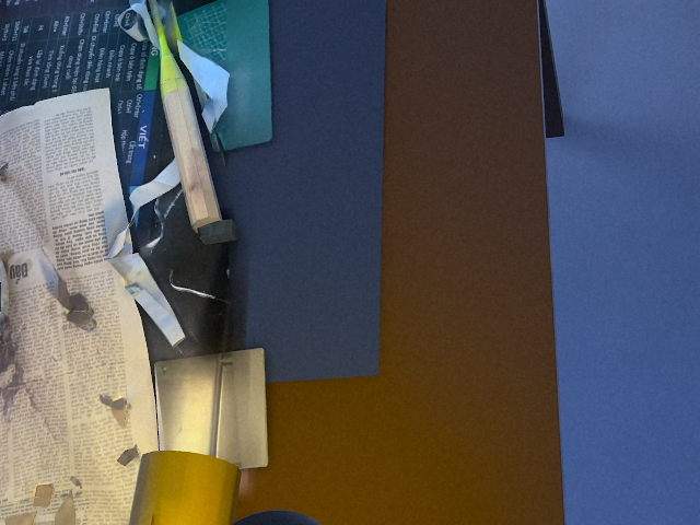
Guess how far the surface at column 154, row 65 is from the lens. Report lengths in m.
1.33 metres.
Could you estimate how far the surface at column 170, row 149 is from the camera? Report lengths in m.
1.28 metres.
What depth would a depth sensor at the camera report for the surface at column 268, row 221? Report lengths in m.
1.22 metres.
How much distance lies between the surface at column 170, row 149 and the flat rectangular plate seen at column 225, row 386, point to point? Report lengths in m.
0.28 metres.
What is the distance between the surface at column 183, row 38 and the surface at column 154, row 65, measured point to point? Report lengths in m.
0.04 metres.
